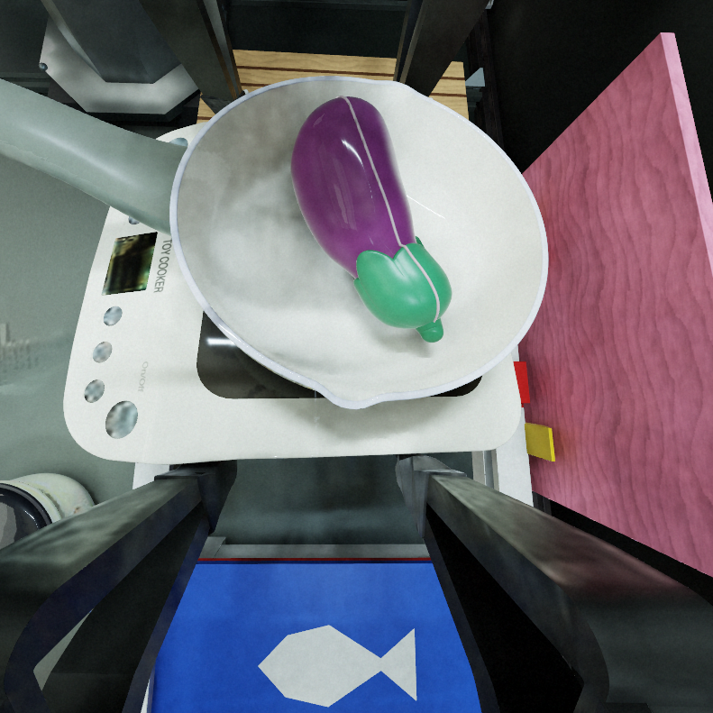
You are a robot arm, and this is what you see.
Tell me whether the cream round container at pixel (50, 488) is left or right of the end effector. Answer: left
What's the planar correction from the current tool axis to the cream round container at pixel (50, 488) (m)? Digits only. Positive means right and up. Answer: (-0.24, -0.11)
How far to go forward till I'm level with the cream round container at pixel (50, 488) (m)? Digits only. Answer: 0.10
